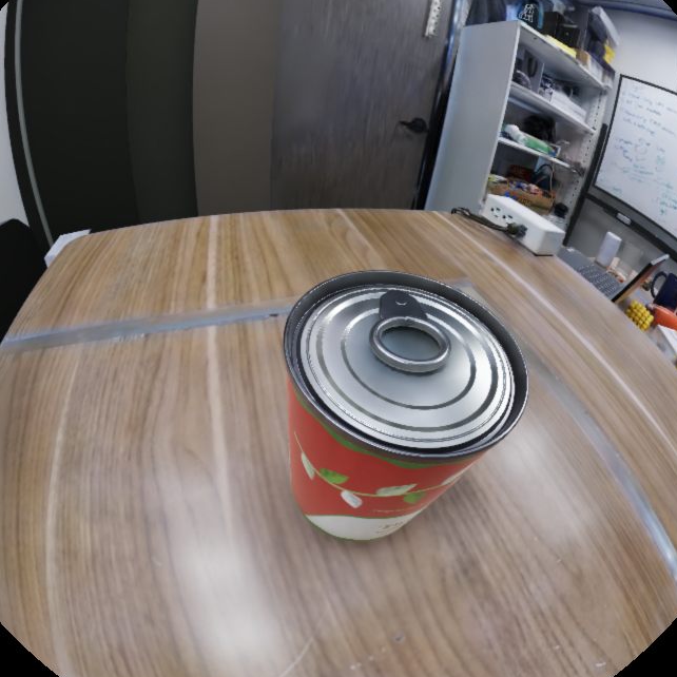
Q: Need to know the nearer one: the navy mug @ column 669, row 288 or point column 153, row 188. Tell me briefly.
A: That's the navy mug @ column 669, row 288.
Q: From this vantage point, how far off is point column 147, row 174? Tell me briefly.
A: Maybe 1.129 m.
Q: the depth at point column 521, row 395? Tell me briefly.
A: That's 0.070 m.
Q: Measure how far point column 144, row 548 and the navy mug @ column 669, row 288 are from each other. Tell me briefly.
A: Roughly 1.061 m in a straight line.
